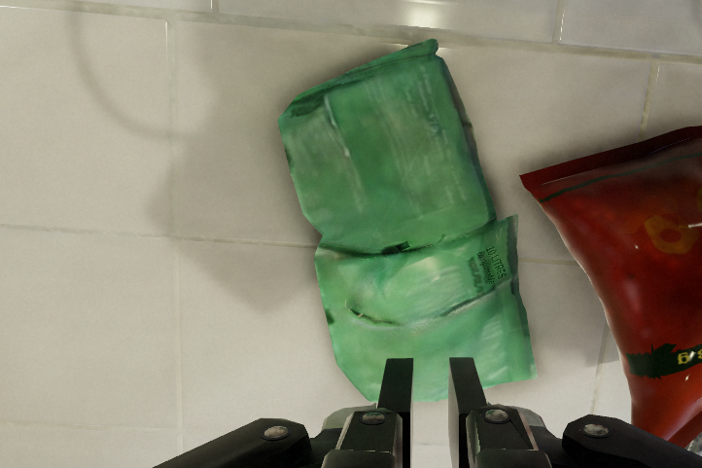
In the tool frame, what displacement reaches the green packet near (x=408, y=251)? left by 10 millimetres, up by 17 millimetres, forward by 128 millimetres
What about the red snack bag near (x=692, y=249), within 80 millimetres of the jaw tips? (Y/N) N
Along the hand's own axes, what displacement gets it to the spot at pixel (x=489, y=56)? right by 27 millimetres, up by 109 millimetres, forward by 119 millimetres
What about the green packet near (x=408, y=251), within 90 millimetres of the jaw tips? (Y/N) N
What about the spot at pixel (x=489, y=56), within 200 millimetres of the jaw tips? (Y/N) Y
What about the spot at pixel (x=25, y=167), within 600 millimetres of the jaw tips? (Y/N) Y
